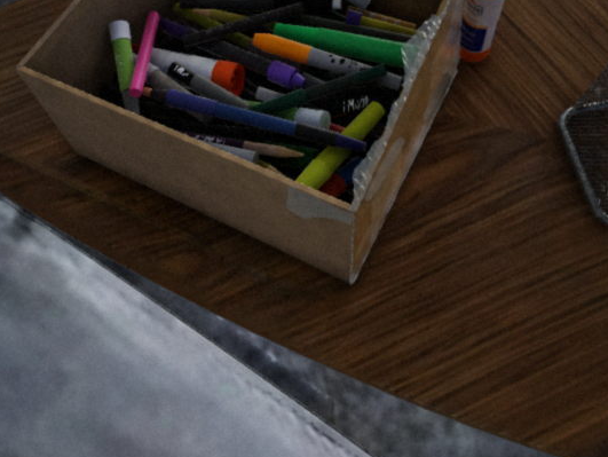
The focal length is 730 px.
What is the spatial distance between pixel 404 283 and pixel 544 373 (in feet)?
0.345

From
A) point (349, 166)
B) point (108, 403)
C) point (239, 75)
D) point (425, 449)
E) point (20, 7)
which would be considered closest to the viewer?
point (349, 166)

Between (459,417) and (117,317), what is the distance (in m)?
0.540

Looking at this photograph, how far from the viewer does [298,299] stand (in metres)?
0.494

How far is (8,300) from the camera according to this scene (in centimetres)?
89.8

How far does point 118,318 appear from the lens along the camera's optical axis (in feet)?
2.914

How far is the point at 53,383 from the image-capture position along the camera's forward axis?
33.10 inches

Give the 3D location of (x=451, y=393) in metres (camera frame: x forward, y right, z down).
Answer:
(0.463, 0.093, 0.104)

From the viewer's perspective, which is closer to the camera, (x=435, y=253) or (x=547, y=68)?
(x=435, y=253)

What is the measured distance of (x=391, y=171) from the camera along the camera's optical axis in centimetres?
46.0

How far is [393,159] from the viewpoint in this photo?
0.452 meters

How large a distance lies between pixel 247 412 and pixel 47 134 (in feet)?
1.342

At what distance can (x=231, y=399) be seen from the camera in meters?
0.836

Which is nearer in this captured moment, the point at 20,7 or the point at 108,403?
the point at 20,7

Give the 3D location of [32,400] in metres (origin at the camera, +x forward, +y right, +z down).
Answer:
(0.835, -0.308, 0.195)

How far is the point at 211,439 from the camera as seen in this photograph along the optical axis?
2.639ft

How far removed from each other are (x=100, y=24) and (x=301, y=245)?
0.209 metres
